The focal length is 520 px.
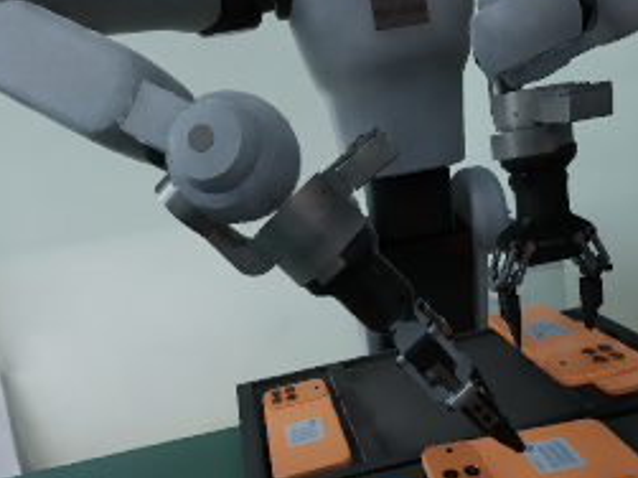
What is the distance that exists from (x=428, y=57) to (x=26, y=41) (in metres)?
0.465

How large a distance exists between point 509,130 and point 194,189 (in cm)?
29.5

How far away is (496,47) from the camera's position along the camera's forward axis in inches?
18.01

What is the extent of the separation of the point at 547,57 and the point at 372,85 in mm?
272

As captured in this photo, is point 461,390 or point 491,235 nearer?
point 461,390

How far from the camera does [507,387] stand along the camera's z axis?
563 mm

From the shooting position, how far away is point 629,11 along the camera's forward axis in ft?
1.502

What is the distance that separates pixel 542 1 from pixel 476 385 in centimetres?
31.7

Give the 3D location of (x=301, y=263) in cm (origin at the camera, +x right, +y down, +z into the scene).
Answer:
(-1.1, 1.8, 36.9)

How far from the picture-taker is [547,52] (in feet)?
1.467

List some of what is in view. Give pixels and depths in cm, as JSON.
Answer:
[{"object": "phone", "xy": [580, 362], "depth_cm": 46.1}]

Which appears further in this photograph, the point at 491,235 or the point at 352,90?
the point at 491,235

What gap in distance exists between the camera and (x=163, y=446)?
0.604m

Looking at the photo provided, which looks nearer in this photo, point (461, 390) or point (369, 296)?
point (461, 390)

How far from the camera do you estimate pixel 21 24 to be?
0.400 m

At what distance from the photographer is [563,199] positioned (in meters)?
0.481

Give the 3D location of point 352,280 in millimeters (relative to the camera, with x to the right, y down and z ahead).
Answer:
(25, 31, 375)

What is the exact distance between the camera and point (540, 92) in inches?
17.39
